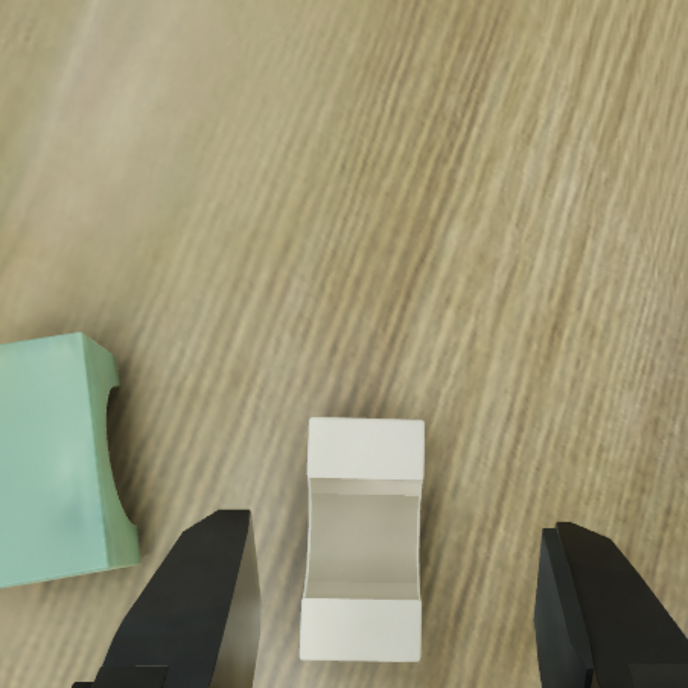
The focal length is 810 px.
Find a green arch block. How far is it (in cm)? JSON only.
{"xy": [31, 404], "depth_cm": 20.5}
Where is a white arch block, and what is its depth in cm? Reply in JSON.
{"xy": [381, 454], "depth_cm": 20.8}
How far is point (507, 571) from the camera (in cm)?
23.4
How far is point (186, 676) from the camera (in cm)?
11.1
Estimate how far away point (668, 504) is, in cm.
23.9
